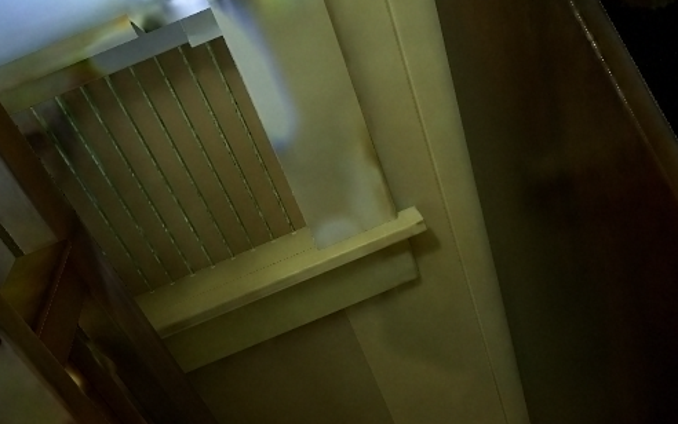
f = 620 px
the spot at (x=392, y=186) z distance from camera:
33 inches
point-to-point distance the spot at (x=330, y=120)–the spot at (x=228, y=176):
7 inches
Euclidean the spot at (x=148, y=160)–the spot at (x=393, y=72):
13 inches
est. distance the spot at (x=121, y=181) to the spot at (x=392, y=186):
14 inches
depth at the spot at (x=330, y=120):
30 inches
the spot at (x=393, y=72) vs the spot at (x=627, y=128) closest:
The spot at (x=627, y=128)
estimated depth of the spot at (x=121, y=181):
32 inches
the spot at (x=228, y=176) depth (from camera):
33 inches
